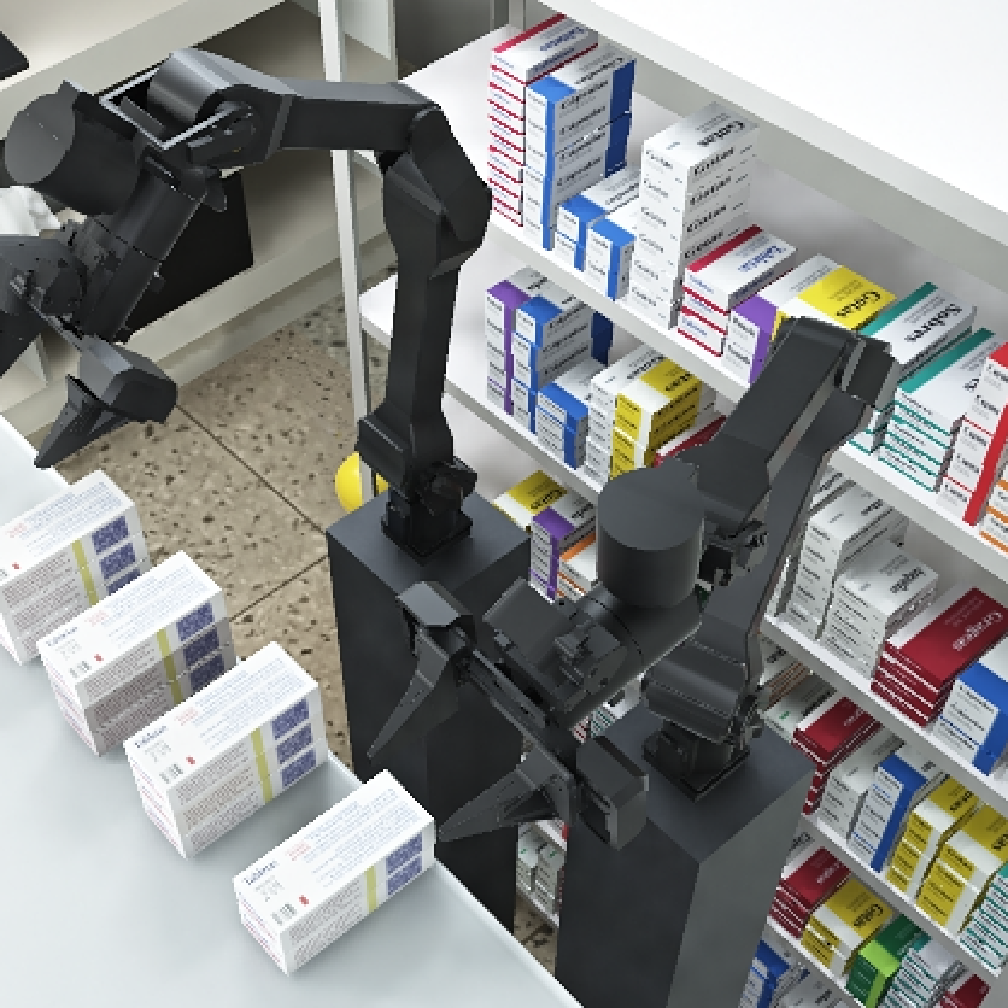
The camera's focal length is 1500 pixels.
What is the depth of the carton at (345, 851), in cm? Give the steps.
Physical span ≈ 11.1 cm
Edges: (254, 921), (414, 800)
Span in the image = sqrt((414 - 254)^2 + (921 - 800)^2) = 201 px
Distance = focal length * physical span / span in the image = 1500 * 11.1 / 201 = 82.8 cm
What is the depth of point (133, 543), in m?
0.983
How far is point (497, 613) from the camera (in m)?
0.809
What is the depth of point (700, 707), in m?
1.125
